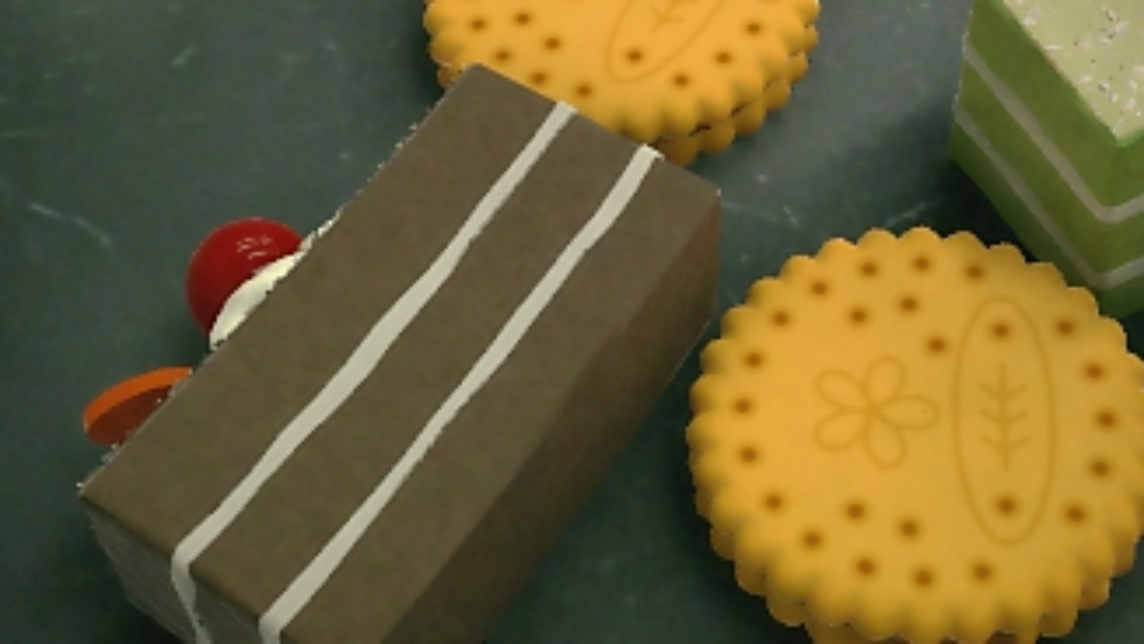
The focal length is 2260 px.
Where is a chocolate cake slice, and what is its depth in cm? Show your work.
Position in the image: (558, 323)
Edges: (200, 241), (583, 505)
Span in pixels = sqrt((583 - 200)^2 + (505 - 241)^2) = 465 px
Actual span: about 4.9 cm
Depth = focal length * actual span / span in pixels = 2260 * 4.9 / 465 = 23.8 cm
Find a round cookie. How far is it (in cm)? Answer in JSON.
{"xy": [1002, 498], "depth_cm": 22.4}
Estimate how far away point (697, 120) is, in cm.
26.1
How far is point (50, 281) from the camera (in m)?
0.262
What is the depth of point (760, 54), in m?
0.264
